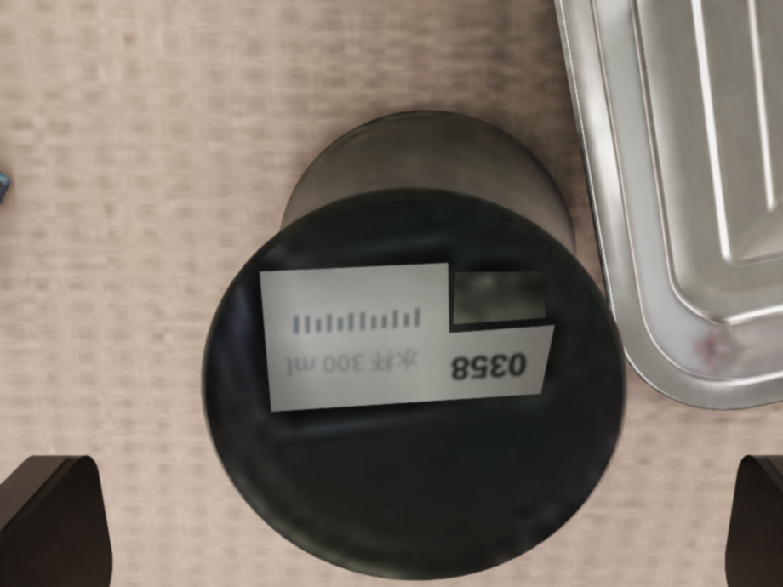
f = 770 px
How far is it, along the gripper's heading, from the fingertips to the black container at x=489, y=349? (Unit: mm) 35 millimetres
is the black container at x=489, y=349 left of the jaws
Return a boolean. False
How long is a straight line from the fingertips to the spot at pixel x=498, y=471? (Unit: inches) 1.7 inches
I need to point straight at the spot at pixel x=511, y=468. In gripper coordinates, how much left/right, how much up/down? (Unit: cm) 1.7 centimetres to the right, 1.7 centimetres down
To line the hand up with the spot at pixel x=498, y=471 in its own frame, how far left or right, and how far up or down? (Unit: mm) 15 millimetres to the right, 18 millimetres down
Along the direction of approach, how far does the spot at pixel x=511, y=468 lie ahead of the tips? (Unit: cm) 3.5 centimetres
